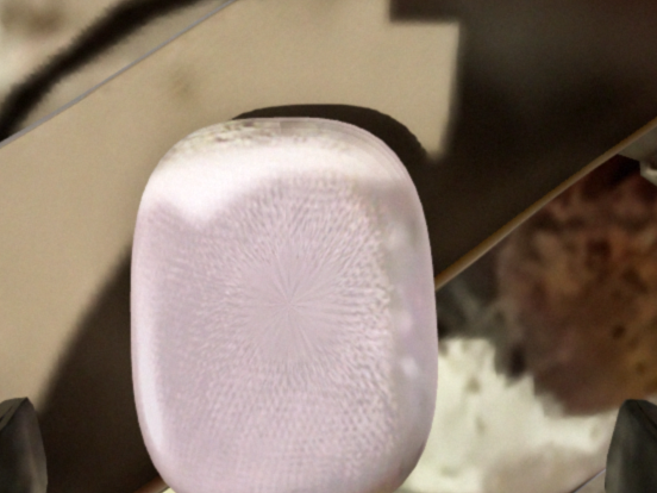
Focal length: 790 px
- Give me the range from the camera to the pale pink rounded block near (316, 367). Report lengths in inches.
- 4.5 in
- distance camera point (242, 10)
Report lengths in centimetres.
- 15.1 cm
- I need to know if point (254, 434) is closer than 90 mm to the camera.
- Nope
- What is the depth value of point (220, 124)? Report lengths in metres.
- 0.127 m
